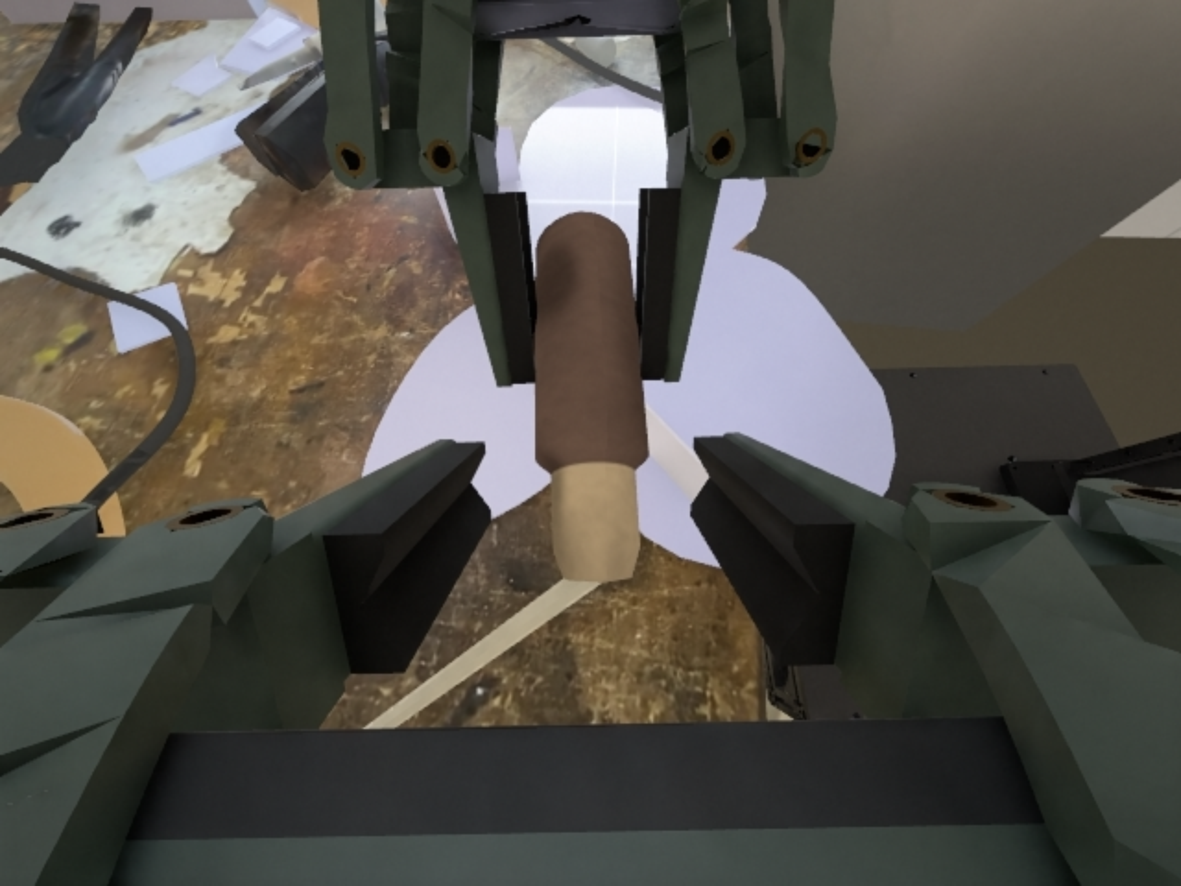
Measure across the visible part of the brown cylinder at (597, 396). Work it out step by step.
True size ≈ 3.2 cm
Edges: (535, 396), (644, 396)
Size in pixels = 644 - 535 = 109 px
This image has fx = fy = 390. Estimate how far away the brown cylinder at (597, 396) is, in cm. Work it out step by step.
Distance from the camera = focal length × true size / size in pixels = 390 × 3.2 / 109 = 11.4 cm
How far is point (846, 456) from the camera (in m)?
0.25
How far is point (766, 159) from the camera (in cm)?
8.8
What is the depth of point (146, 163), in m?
0.37
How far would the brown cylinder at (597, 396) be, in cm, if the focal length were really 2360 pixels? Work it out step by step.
Distance from the camera = focal length × true size / size in pixels = 2360 × 3.2 / 109 = 69.3 cm
